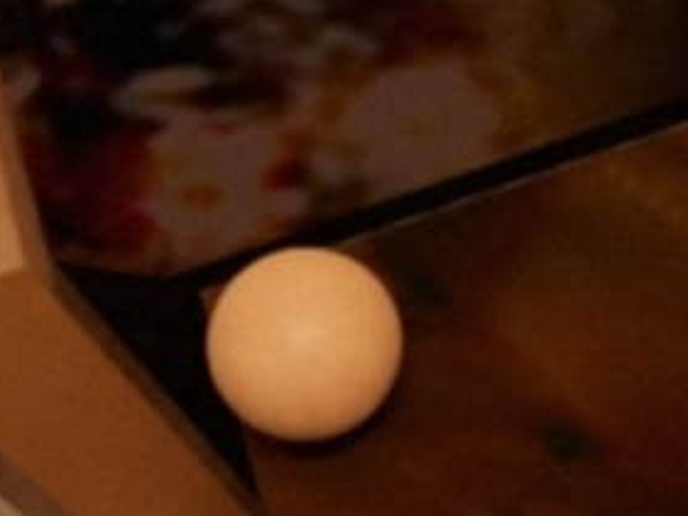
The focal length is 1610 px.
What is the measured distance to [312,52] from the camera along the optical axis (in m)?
0.468

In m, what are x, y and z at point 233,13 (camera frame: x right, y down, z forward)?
(-0.033, -0.073, 0.483)

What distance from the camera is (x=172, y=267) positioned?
0.446 meters

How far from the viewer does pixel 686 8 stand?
0.444 m

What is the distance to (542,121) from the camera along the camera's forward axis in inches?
17.26

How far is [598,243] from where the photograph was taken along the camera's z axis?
1.369 ft

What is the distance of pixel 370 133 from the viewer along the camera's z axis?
45.0 cm

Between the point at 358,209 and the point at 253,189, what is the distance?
1.25 inches

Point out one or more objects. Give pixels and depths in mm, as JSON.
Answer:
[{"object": "ball", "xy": [299, 360], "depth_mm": 377}]

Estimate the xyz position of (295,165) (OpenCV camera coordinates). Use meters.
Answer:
(-0.014, -0.026, 0.451)

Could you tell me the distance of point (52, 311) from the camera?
48.3 cm

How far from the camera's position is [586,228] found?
1.378 ft

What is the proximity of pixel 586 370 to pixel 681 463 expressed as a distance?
3.3 centimetres
